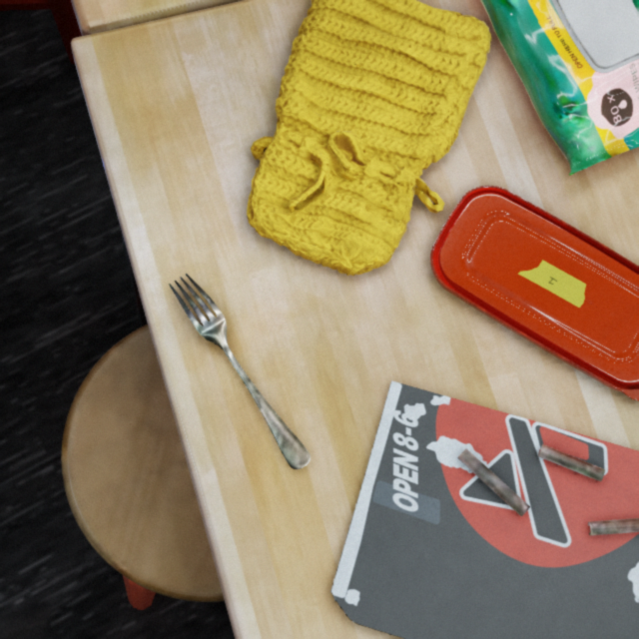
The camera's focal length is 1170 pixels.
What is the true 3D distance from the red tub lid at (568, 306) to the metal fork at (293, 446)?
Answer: 285 mm
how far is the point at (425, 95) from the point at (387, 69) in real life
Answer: 44 mm
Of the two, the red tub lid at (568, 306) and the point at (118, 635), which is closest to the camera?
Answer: The red tub lid at (568, 306)
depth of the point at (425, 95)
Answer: 1115 mm
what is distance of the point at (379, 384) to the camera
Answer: 1054 mm
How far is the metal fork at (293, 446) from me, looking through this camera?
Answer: 1028 mm
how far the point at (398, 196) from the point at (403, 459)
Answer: 243 mm
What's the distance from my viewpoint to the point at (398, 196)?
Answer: 1083 mm
